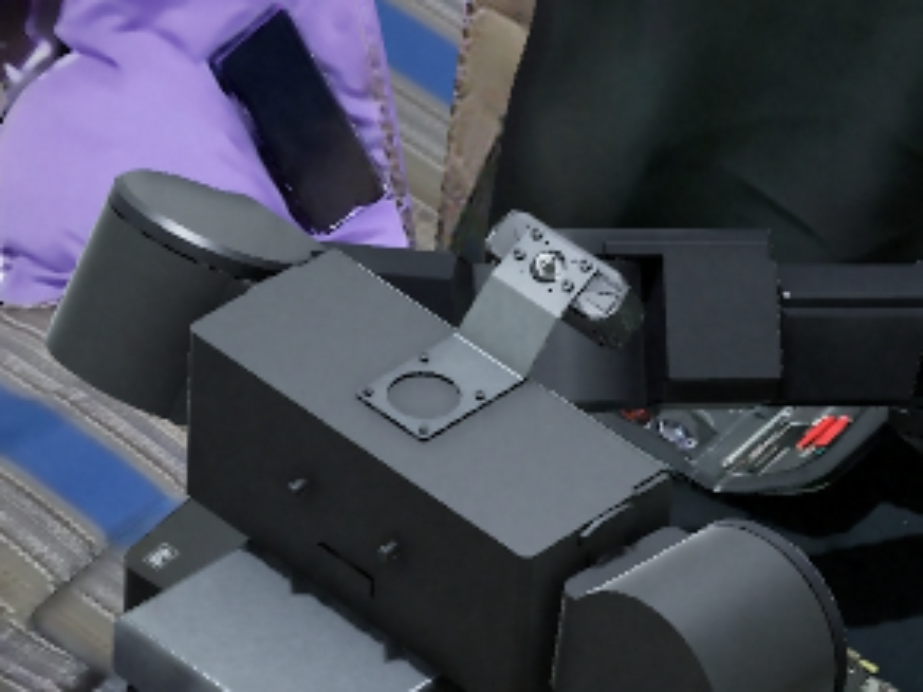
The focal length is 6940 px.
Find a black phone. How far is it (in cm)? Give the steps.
Location: (271, 52)
Endpoints: (263, 145), (339, 102)
Size in the image = sqrt((339 - 263)^2 + (145 - 102)^2) = 87 px
Real size ≈ 6.3 cm
Distance = focal length * real size / size in the image = 6940 * 6.3 / 87 = 502.6 cm
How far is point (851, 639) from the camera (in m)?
4.368
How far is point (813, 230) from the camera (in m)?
4.624
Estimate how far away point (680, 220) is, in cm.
467.8
